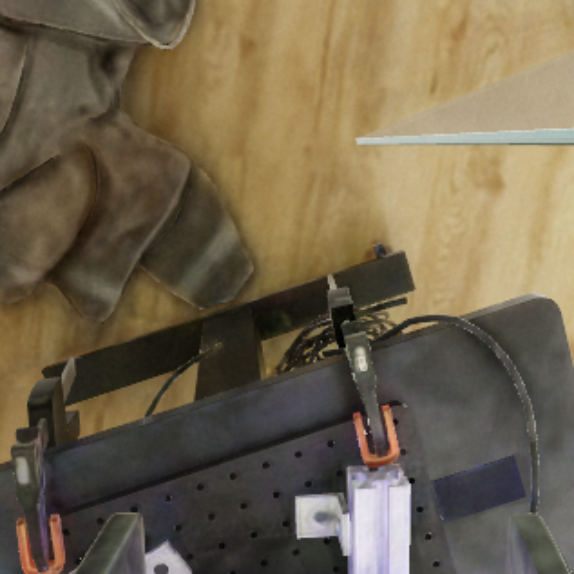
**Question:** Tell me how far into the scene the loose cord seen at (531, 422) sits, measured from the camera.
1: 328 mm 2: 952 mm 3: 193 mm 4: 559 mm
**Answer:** 4

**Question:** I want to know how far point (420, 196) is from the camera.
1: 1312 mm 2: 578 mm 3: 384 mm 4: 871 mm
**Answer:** 1

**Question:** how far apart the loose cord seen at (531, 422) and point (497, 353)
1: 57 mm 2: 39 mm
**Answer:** 1

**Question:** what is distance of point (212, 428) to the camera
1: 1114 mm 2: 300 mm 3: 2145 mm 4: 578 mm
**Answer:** 4

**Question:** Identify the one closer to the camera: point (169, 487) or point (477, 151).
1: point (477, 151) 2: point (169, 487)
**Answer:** 2

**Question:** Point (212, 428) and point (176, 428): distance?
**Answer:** 26 mm

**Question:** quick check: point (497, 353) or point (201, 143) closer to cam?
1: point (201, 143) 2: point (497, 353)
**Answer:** 2

